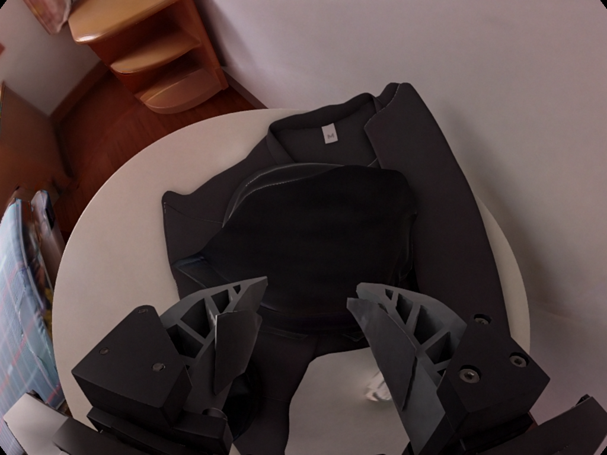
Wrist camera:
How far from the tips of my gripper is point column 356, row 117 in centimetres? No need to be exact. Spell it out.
Twenty-seven centimetres
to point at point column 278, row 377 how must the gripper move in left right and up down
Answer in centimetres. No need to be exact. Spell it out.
Left by three centimetres / down by seventeen centimetres
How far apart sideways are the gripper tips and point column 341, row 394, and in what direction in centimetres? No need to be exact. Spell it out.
Right by four centimetres
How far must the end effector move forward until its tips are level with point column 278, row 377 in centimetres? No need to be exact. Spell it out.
Ten centimetres
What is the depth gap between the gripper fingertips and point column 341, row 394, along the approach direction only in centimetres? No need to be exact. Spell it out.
Eight centimetres
